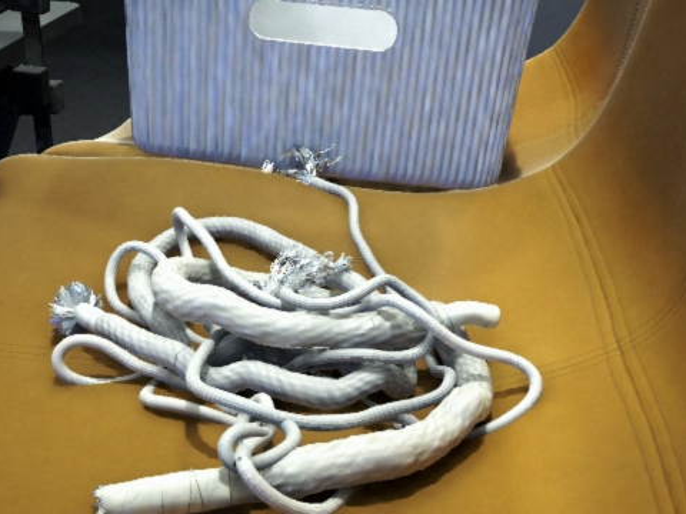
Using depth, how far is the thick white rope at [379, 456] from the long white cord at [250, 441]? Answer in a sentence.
The actual distance between the thick white rope at [379, 456] and the long white cord at [250, 441] is close to 2.1 in.
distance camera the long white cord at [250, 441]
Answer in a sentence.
The picture puts the long white cord at [250, 441] at a depth of 14.7 in.
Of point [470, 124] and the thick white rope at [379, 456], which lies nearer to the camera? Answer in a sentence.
Of point [470, 124] and the thick white rope at [379, 456], the camera is closer to the thick white rope at [379, 456].
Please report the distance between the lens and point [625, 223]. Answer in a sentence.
Measured from the camera, point [625, 223] is 21.3 in away.
